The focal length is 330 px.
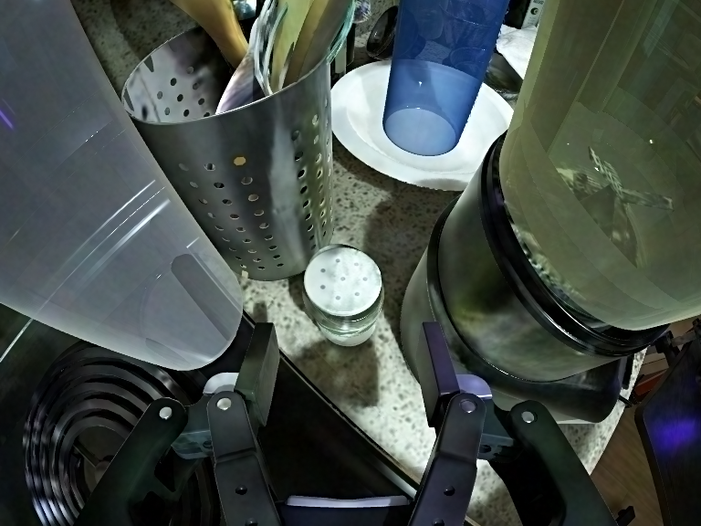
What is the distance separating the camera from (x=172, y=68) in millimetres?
170

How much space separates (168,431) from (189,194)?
0.134 metres

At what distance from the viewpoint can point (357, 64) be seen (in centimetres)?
42.6

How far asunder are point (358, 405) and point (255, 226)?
0.508 feet

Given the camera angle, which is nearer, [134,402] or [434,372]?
[434,372]

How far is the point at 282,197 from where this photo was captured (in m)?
0.184

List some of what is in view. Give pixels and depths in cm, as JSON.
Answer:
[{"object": "seasoning shaker", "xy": [354, 332], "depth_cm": 19.5}, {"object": "pale green whisk", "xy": [266, 63], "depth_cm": 13.5}]

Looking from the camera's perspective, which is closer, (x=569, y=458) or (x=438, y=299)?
(x=569, y=458)

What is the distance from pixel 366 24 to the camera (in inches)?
18.10

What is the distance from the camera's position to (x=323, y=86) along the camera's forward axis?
0.149 metres

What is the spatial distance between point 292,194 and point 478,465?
0.815 ft

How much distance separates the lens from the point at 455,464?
0.217 feet

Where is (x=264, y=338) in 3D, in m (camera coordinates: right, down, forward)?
(-0.032, 0.028, 0.116)

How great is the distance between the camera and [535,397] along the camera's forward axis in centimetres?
16.0

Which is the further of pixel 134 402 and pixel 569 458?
pixel 134 402

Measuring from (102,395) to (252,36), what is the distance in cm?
26.4

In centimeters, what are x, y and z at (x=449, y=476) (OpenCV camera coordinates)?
(2.3, 5.0, 6.3)

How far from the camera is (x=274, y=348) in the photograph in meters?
0.124
